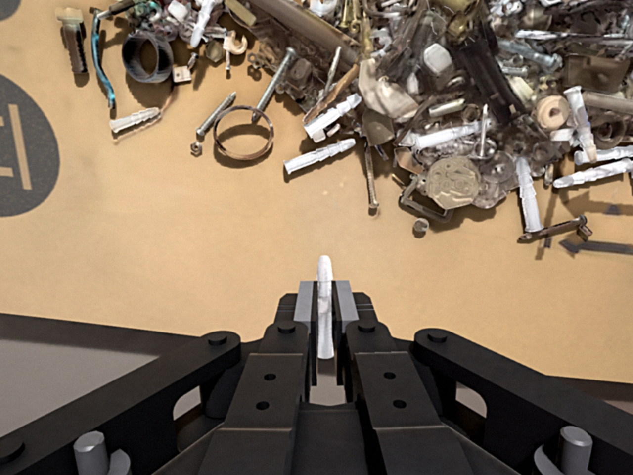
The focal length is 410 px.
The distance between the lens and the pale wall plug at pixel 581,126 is 7.7 in.
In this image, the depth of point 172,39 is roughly 7.7 in.
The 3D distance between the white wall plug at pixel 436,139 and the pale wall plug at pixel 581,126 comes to 2.7 in.
